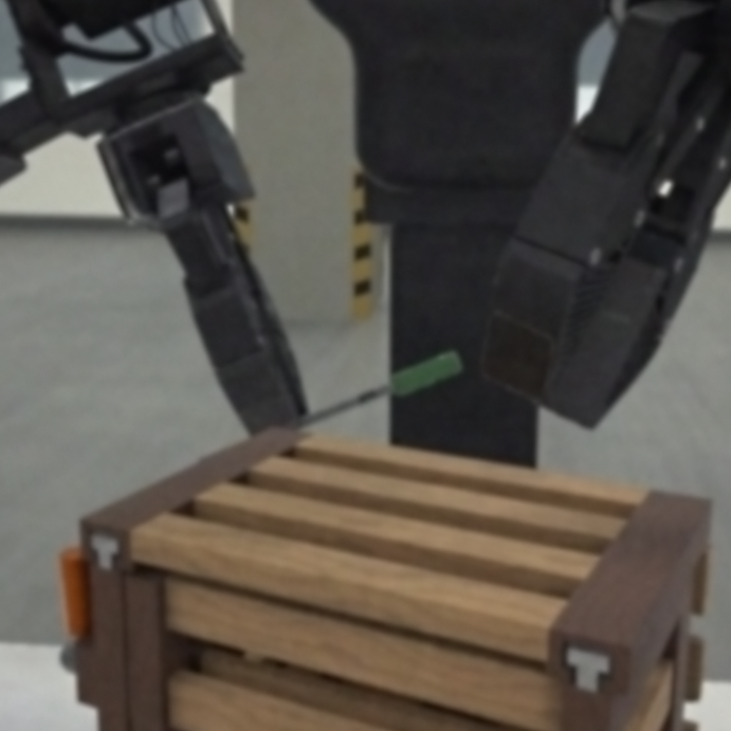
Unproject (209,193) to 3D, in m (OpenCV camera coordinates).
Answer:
(-0.076, -0.085, 0.516)

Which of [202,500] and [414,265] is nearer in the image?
[202,500]

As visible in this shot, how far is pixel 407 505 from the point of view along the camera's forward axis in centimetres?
33.5

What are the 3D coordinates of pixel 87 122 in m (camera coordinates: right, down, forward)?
(-0.143, -0.125, 0.542)

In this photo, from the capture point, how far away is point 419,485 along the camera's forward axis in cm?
34.7

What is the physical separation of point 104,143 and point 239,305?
0.336ft

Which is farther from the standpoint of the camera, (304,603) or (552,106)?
(552,106)

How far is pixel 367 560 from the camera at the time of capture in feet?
0.95

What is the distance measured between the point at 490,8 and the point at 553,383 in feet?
1.73

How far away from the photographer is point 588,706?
252 mm

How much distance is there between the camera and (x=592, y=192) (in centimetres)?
30.7

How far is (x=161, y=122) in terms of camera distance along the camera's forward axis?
0.50 meters

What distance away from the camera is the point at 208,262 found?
0.50 metres

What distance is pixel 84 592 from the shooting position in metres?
0.33

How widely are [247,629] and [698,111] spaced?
20.7 centimetres

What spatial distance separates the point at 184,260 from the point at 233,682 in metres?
0.23

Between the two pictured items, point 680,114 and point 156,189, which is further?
point 156,189
